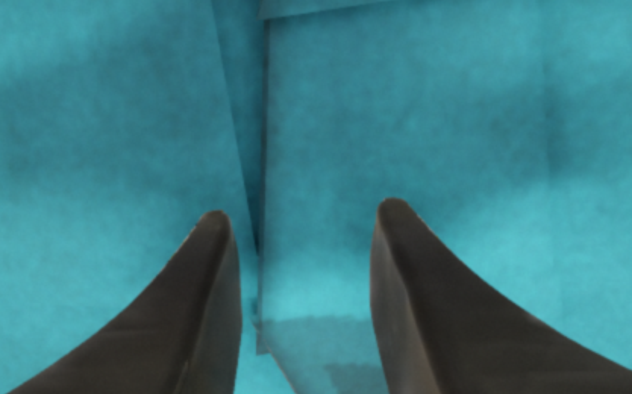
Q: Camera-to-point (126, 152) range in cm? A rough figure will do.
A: 14
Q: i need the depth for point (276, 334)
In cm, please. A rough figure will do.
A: 15
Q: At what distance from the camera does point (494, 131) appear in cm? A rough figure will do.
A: 14
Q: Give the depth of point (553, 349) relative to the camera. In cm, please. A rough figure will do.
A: 7
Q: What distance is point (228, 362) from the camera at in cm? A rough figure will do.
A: 11
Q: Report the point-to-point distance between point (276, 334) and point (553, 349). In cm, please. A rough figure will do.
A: 9
